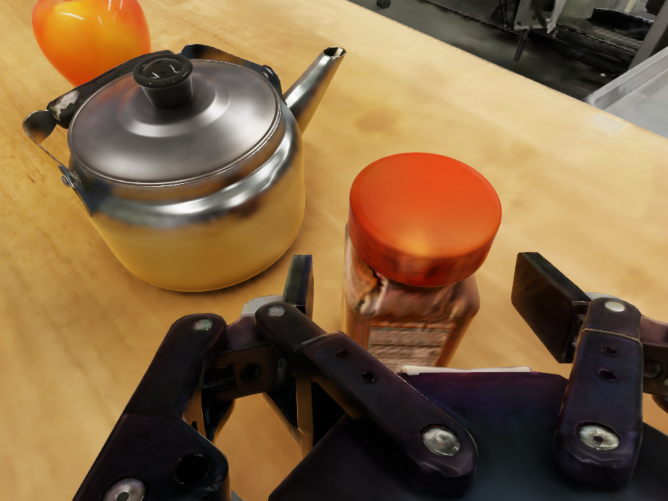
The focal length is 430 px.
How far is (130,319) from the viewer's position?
21.9 cm

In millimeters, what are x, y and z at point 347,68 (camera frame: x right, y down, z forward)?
(11, -154, 359)

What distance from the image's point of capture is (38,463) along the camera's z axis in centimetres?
18.0

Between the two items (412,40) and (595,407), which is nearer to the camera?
(595,407)

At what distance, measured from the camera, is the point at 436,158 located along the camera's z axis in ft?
0.446

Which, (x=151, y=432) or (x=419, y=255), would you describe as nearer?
(x=151, y=432)

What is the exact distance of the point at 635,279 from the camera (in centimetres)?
23.2

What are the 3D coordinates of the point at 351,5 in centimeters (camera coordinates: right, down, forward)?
(1.8, -25.1, 43.1)

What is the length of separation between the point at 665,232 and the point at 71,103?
0.339 metres

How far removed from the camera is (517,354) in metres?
0.207

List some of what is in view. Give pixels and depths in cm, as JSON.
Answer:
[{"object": "silver kettle lid", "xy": [171, 125], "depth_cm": 18.1}]

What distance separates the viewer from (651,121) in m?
0.775

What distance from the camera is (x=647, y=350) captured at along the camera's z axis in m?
0.113

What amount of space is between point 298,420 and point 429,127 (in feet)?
0.836

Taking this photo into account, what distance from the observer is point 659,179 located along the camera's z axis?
0.276 meters

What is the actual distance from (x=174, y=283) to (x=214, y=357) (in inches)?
4.53

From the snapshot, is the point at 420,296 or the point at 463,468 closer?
the point at 463,468

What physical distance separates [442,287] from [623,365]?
5.0 cm
